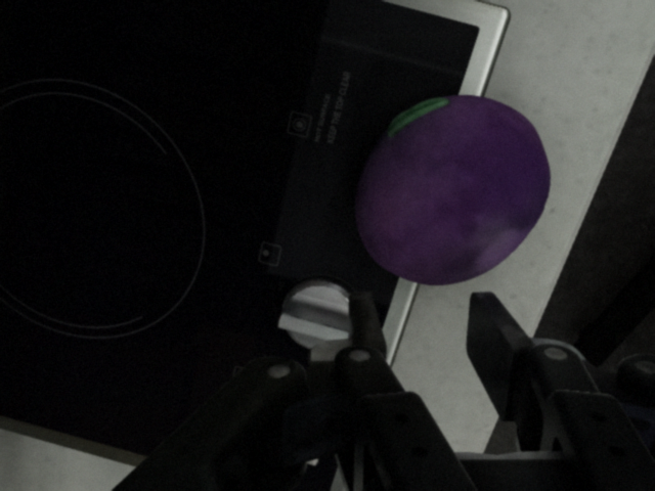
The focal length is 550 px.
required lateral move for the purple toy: right
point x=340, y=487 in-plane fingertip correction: 18 millimeters to the left and 166 millimeters down
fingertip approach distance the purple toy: 41 millimeters
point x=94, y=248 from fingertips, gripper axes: 150 millimeters to the left, 18 millimeters down and 128 millimeters forward
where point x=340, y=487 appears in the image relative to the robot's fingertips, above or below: below
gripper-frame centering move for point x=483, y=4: 42 millimeters to the right and 100 millimeters up
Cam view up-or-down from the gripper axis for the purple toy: up
